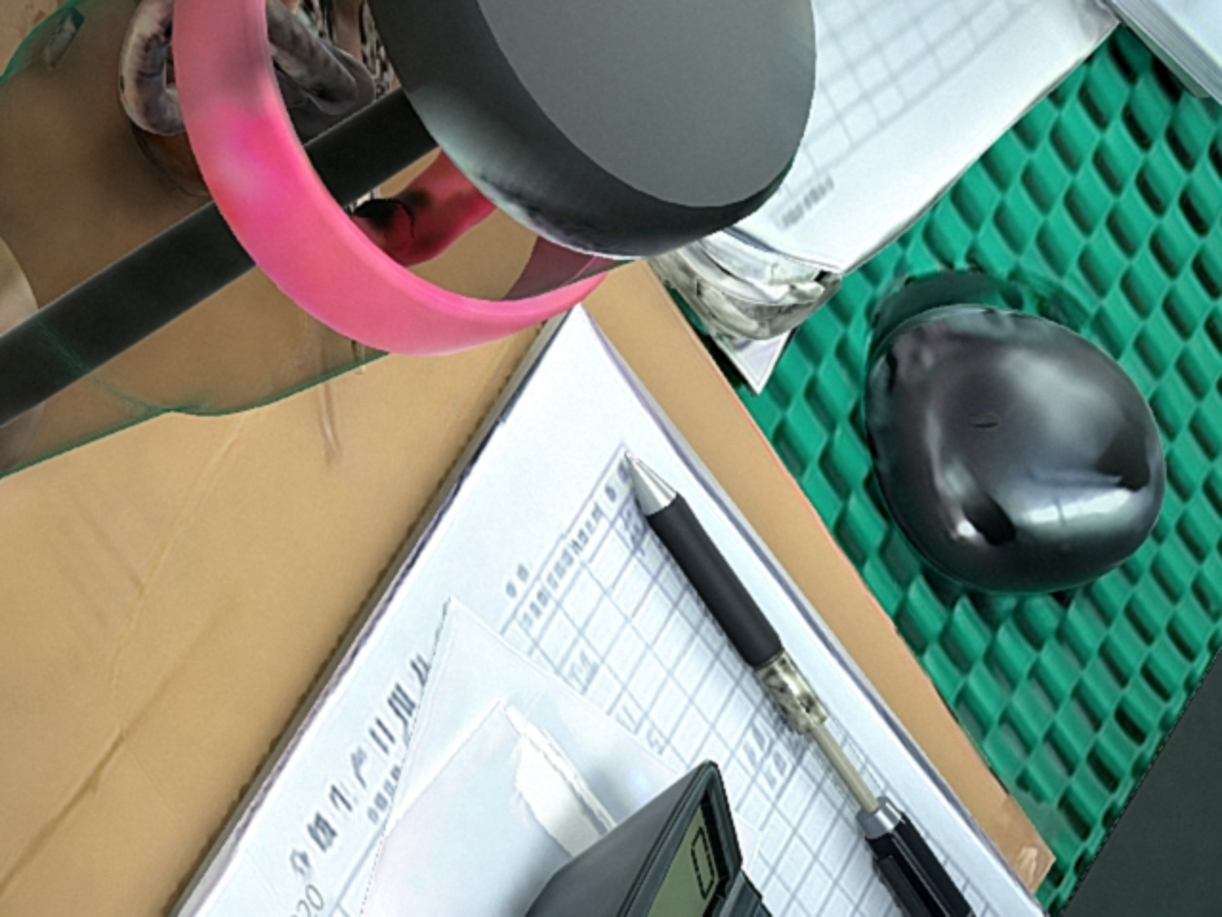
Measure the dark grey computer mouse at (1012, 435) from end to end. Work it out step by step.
Real size ≈ 6.9 cm
Endpoints: (987, 305), (1044, 591)
Apparent size = √((1044 - 987)² + (591 - 305)²) = 292 px
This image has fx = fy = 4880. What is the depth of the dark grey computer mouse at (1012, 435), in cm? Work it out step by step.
Distance = focal length × real size / apparent size = 4880 × 6.9 / 292 = 115.3 cm
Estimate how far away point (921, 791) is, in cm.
109.7
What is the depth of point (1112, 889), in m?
2.441
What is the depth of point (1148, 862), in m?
2.470
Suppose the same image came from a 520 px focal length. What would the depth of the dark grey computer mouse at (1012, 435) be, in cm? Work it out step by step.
Distance = focal length × real size / apparent size = 520 × 6.9 / 292 = 12.3 cm
